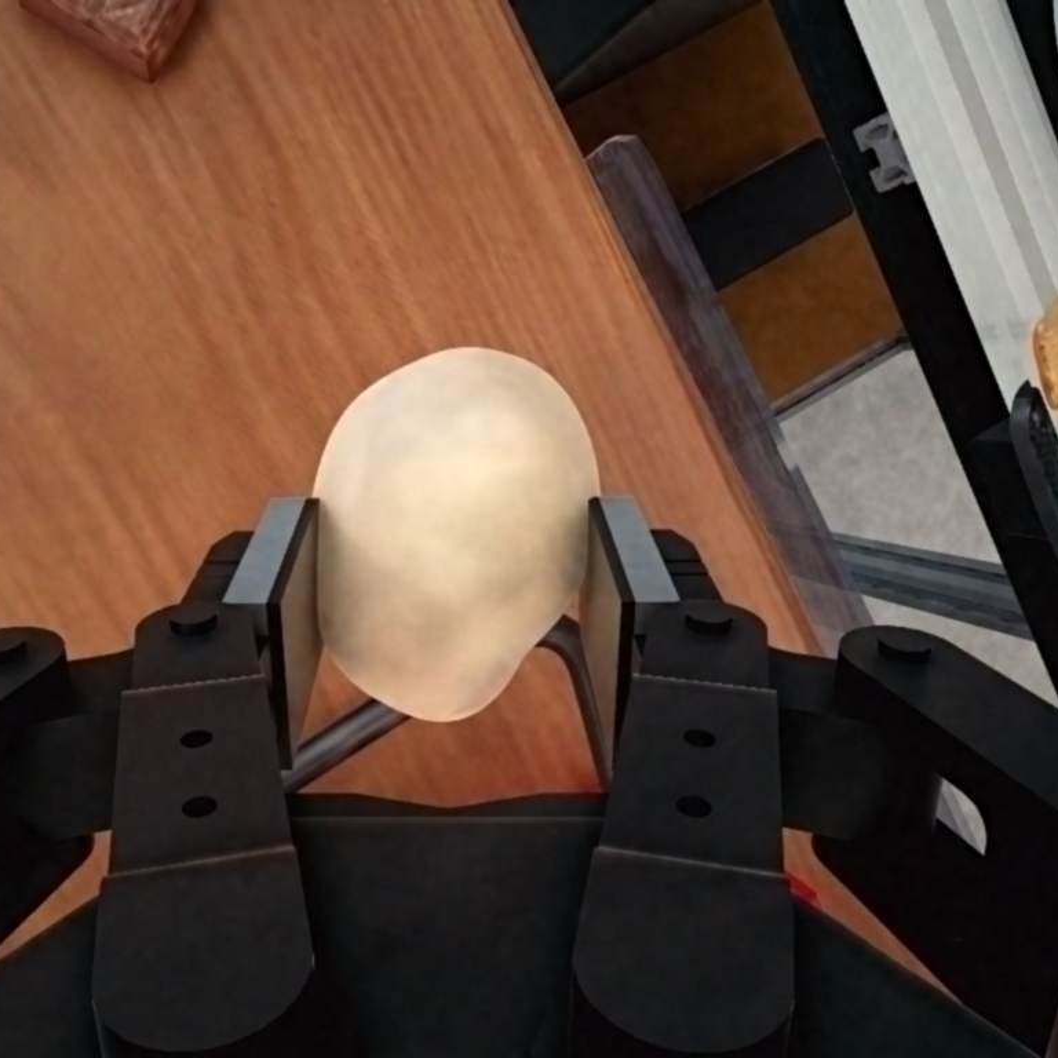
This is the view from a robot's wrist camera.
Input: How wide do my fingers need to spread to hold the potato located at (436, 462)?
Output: 0.037 m
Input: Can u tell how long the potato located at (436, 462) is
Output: 0.053 m
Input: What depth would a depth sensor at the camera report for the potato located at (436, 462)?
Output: 0.148 m
